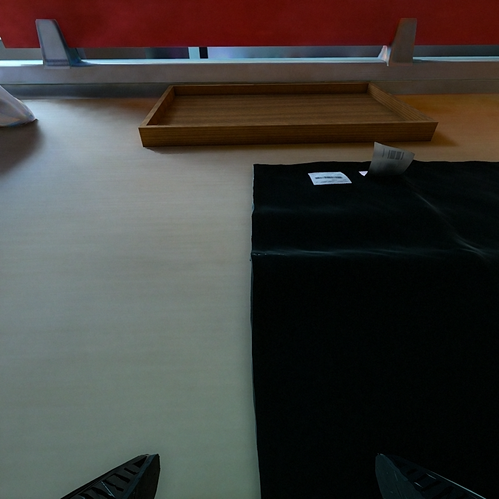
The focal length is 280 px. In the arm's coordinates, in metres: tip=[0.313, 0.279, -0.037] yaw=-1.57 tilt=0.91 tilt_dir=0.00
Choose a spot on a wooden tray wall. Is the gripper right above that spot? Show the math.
Wooden tray wall: at (373, 128)
Going straight down, the gripper lands at: (264, 462)
Error right in the image ≈ 0.157 m
Error up in the image ≈ 0.357 m
Image right, in the arm's axes = (cos(yaw), sin(yaw)) = (cos(-1.57), sin(-1.57)) = (0.001, -1.000)
Image up, in the arm's axes = (-sin(yaw), cos(yaw)) = (1.000, 0.001)
Move = error right × image right + error up × image up = 0.157 × (0.001, -1.000) + 0.357 × (1.000, 0.001) = (0.357, -0.157) m
Goal = tip + move = (0.313, 0.279) + (0.357, -0.157) = (0.670, 0.122) m
Distance to move = √(0.357² + (-0.157)²) = 0.390 m
Lined up (within 0.02 m)? 0.390 ≥ 0.02, so no
